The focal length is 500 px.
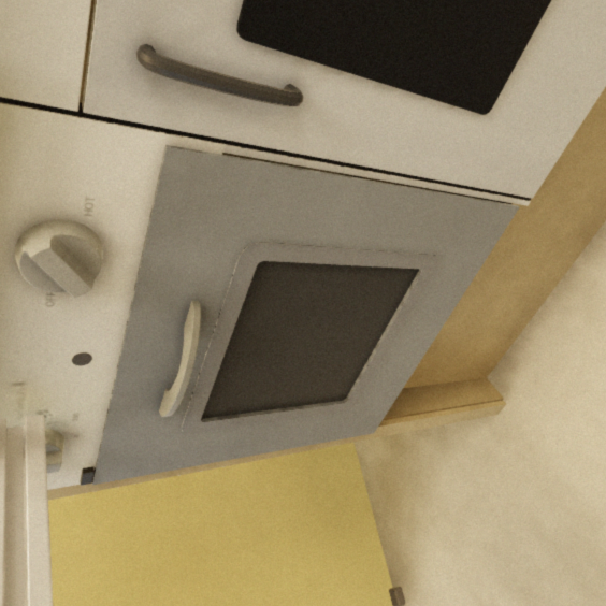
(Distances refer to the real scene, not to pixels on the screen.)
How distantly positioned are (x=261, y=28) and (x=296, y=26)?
1.9 centimetres

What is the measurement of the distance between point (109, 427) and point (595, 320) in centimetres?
58.1

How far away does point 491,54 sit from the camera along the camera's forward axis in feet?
1.052

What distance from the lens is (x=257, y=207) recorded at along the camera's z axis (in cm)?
33.2

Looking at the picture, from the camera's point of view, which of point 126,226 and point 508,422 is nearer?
point 126,226

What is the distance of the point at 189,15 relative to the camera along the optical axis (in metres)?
0.243

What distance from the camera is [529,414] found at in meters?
0.721

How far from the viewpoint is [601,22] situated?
340 millimetres

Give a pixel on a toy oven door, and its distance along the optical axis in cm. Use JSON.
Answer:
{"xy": [316, 346], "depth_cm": 46.4}

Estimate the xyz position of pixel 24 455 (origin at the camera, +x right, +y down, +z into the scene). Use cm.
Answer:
(-10.8, 5.9, 20.7)

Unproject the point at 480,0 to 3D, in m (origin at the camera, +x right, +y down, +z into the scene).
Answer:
(0.109, -0.186, 0.292)

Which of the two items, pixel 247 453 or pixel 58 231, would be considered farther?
pixel 247 453

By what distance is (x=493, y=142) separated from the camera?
0.379 meters

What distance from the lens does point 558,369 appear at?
2.231ft

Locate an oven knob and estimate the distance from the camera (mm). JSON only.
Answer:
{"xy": [70, 271], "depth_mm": 291}

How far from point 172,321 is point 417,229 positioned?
0.676 ft

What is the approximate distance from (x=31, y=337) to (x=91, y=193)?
113 mm

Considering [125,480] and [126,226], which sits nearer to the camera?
[126,226]

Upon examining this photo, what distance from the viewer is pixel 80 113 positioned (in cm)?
25.7
